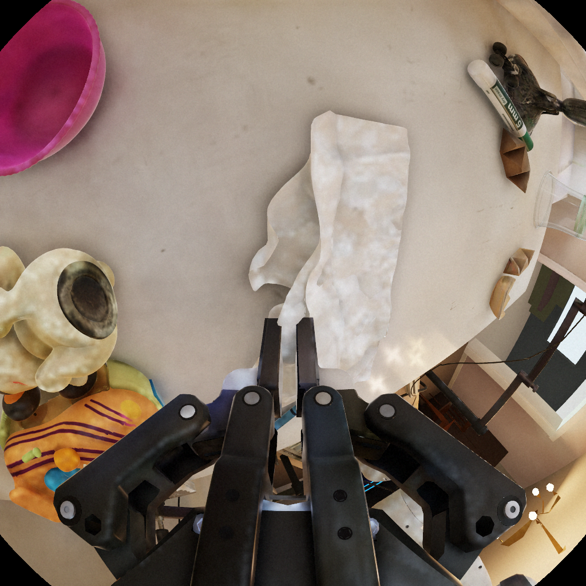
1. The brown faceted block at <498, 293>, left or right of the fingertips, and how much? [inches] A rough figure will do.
My estimate is 11 inches right.
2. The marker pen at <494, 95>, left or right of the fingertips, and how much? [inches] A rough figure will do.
My estimate is 6 inches right.
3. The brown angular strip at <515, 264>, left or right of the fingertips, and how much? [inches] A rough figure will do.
My estimate is 11 inches right.
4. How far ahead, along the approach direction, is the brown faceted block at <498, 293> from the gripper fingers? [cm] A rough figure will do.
Something like 15 centimetres.
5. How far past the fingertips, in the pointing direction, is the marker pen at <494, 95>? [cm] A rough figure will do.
I'd say 9 centimetres.
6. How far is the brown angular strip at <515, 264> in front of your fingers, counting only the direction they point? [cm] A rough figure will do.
The brown angular strip at <515, 264>: 15 centimetres.
